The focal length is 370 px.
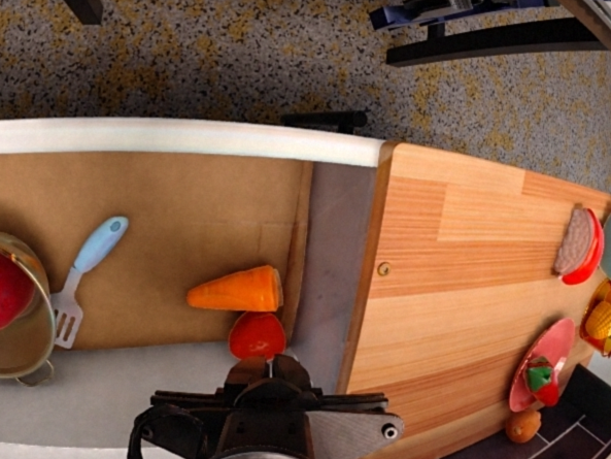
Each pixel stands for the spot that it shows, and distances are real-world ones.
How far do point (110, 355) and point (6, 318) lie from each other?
90 mm

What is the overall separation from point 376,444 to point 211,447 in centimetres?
6.1

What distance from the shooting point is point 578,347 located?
321mm

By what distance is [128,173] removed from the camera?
0.642ft

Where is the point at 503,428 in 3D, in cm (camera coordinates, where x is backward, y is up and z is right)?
(-29.9, -19.8, 20.4)

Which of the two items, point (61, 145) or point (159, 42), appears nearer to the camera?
point (61, 145)

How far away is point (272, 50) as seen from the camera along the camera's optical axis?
2.053 ft

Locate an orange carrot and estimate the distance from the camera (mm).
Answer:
(259,295), 228 mm

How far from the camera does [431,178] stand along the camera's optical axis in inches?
6.79

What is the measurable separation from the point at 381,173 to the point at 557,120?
1.19 metres

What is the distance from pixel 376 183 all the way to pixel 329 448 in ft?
0.39

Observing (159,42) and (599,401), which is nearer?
(599,401)

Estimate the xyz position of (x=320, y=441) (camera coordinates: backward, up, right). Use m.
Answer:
(-0.119, -0.077, 0.007)

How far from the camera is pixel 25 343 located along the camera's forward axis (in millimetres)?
177

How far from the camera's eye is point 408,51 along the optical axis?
64.1 cm

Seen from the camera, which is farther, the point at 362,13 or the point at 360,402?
the point at 362,13

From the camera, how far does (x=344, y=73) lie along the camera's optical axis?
690mm

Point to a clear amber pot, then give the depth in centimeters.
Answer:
[599,326], 27.7 centimeters

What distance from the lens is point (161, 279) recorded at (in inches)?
8.90
